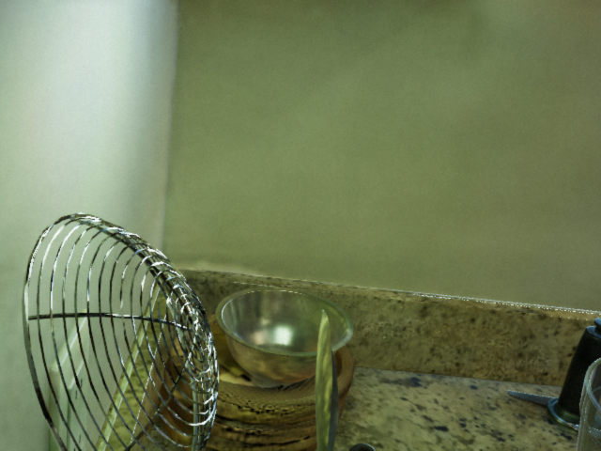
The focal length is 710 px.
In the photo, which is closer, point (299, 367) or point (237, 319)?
point (299, 367)

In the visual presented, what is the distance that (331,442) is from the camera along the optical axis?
38.4 cm

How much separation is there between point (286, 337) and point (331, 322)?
5.5cm

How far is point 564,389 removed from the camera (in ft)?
2.70

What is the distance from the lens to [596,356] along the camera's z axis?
78.9cm

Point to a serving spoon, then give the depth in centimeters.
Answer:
(326, 355), 36.7 centimeters

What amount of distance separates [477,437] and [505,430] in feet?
0.14

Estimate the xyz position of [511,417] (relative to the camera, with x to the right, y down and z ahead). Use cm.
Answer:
(24.9, 22.7, 82.7)

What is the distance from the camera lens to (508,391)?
87.5cm

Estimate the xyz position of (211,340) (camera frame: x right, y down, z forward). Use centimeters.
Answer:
(-4.0, 5.2, 32.0)

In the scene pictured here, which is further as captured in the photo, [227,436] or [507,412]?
[507,412]

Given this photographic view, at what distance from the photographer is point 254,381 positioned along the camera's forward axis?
0.70m

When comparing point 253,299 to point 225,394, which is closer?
point 225,394

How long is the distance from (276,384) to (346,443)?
0.11 m

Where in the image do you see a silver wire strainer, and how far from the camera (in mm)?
(200, 443), 303 mm

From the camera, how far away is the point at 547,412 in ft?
2.76

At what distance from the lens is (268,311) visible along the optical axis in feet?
2.50

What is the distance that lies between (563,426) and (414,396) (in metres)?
0.17

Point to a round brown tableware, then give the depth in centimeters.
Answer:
(307,429), 67.0 centimeters

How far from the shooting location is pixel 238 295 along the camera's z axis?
740 millimetres
